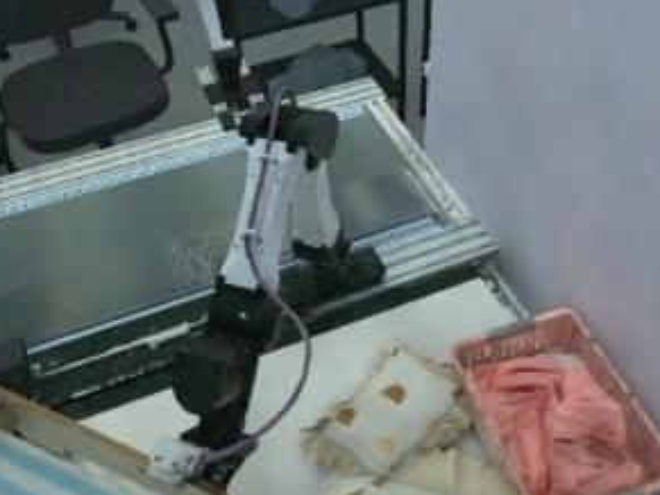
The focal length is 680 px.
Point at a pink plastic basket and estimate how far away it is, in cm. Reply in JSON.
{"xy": [459, 350], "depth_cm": 104.6}
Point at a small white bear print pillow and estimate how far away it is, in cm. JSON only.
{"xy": [425, 423], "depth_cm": 98.2}
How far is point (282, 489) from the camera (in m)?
0.985
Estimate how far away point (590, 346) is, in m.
1.039
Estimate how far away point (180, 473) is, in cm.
74.3
